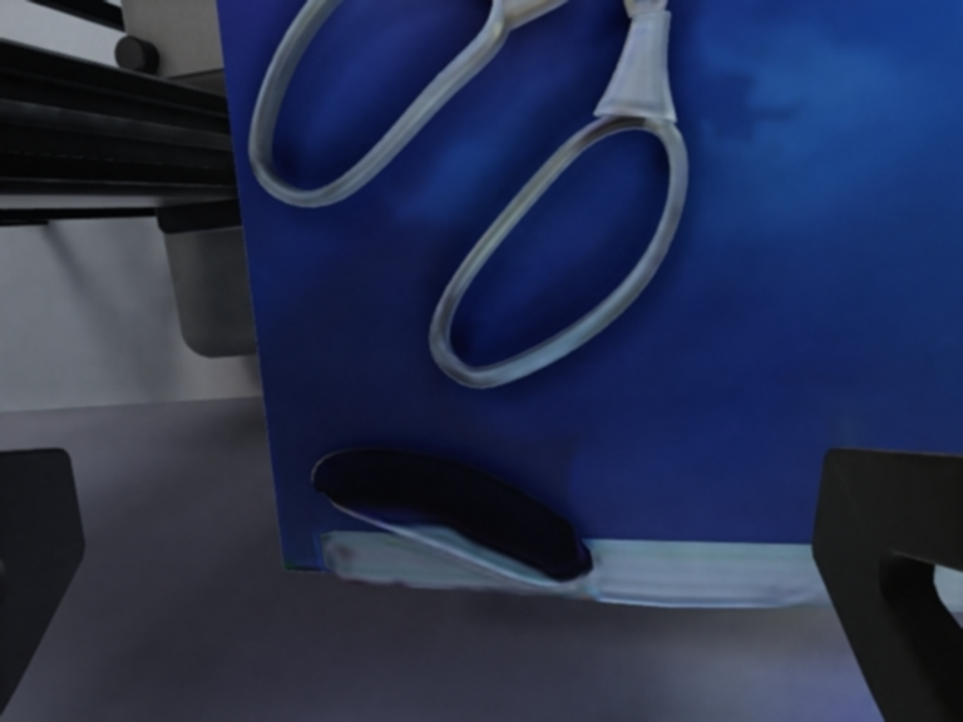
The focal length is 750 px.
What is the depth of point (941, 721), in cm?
6.7
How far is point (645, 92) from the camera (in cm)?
18.7
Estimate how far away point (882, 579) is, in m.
0.076
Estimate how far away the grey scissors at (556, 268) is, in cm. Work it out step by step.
True span ≈ 9.2 cm
Endpoints: (484, 387), (669, 87)
Span in the image = sqrt((669 - 484)^2 + (387 - 87)^2) = 352 px
Distance = focal length * true span / span in the image = 750 * 9.2 / 352 = 19.6 cm
